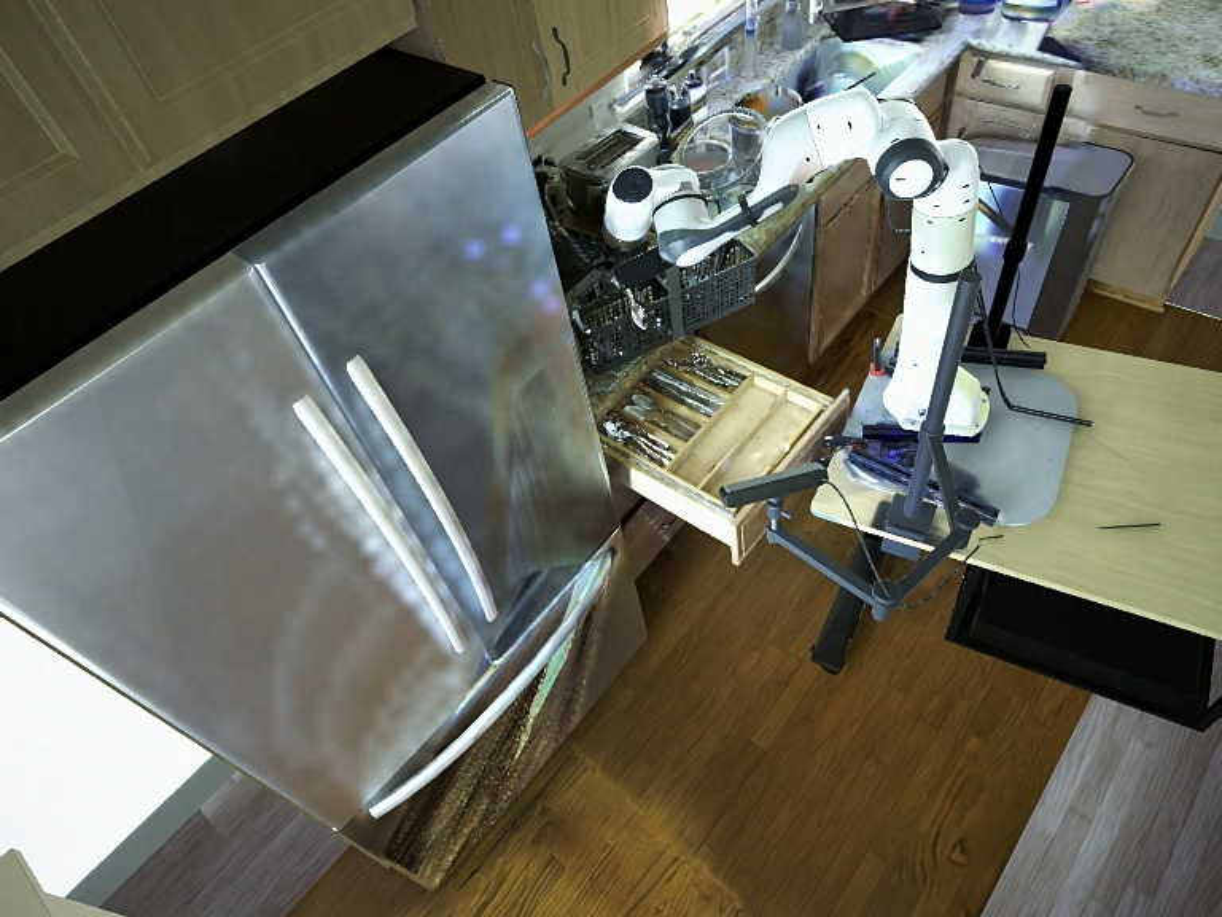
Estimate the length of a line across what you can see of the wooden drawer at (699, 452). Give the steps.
Real span ≈ 45.0 cm
Edges: (660, 504), (766, 367)
Span in pixels = sqrt((766 - 660)^2 + (504 - 367)^2) = 173 px
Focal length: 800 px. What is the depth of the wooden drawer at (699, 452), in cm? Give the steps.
Distance = focal length * real span / span in pixels = 800 * 45.0 / 173 = 208.1 cm
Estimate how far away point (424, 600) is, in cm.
148.4
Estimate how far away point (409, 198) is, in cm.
106.9
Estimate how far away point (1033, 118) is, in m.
2.82
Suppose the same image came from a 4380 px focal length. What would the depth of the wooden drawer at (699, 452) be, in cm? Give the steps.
Distance = focal length * real span / span in pixels = 4380 * 45.0 / 173 = 1139.3 cm
